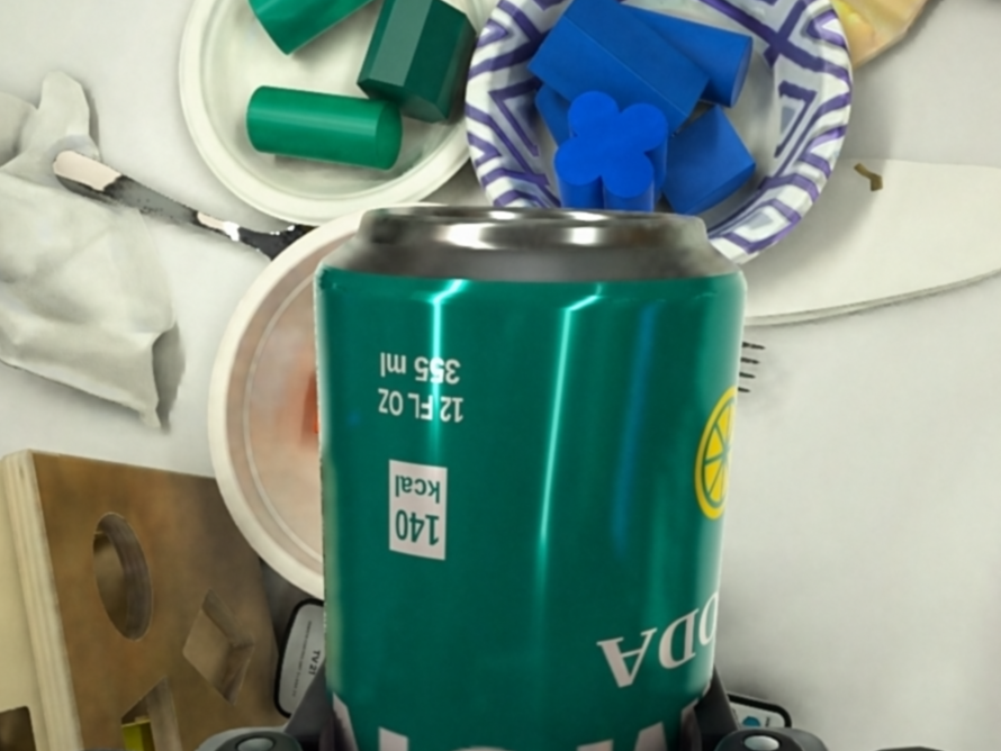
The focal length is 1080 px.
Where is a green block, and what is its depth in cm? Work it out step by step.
Position in the image: (433, 39)
Edges: (371, 39), (463, 70)
Size in the image = sqrt((463 - 371)^2 + (70 - 39)^2) = 97 px
Real size: about 4.0 cm
Depth = focal length * real size / size in the image = 1080 * 4.0 / 97 = 44.5 cm
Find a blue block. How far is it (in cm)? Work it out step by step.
Position in the image: (691, 184)
Edges: (680, 131), (723, 200)
Size in the image = sqrt((723 - 680)^2 + (200 - 131)^2) = 81 px
Real size: about 3.2 cm
Depth = focal length * real size / size in the image = 1080 * 3.2 / 81 = 42.7 cm
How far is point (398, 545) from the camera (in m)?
0.145
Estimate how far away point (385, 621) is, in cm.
14.9
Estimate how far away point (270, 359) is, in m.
0.428
